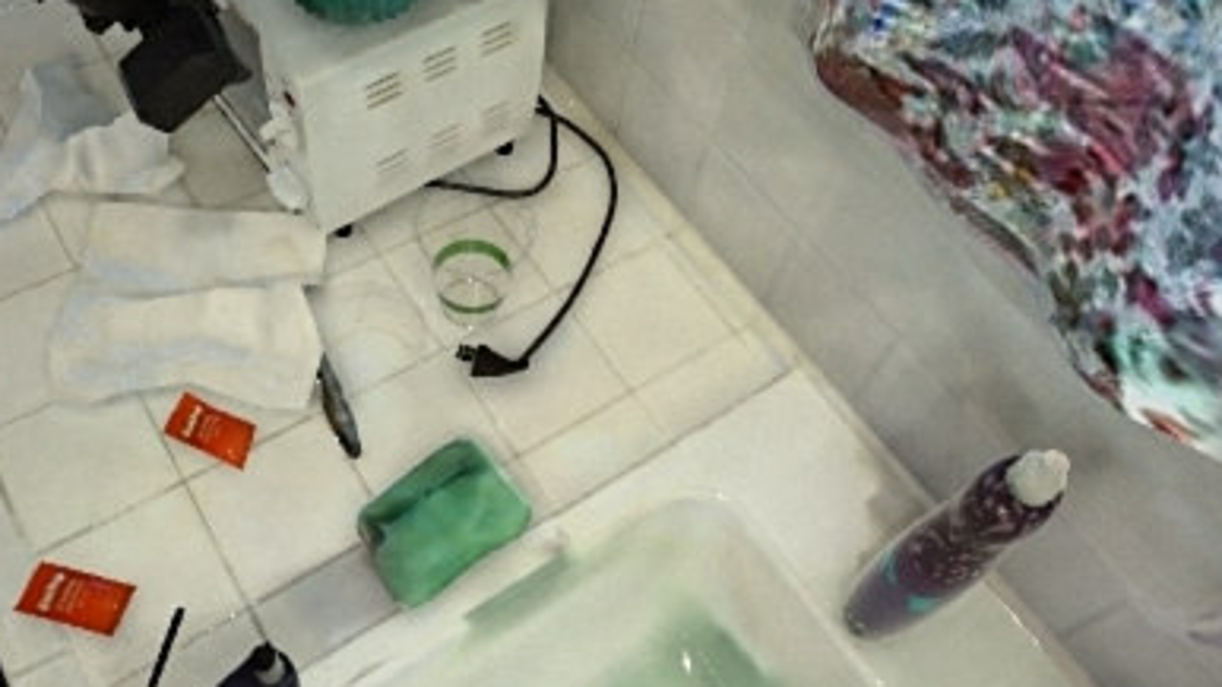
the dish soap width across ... 1.9 inches
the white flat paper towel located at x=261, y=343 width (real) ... 7.7 inches
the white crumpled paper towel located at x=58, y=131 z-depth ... 35.5 inches
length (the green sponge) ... 4.7 inches
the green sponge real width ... 3.3 inches
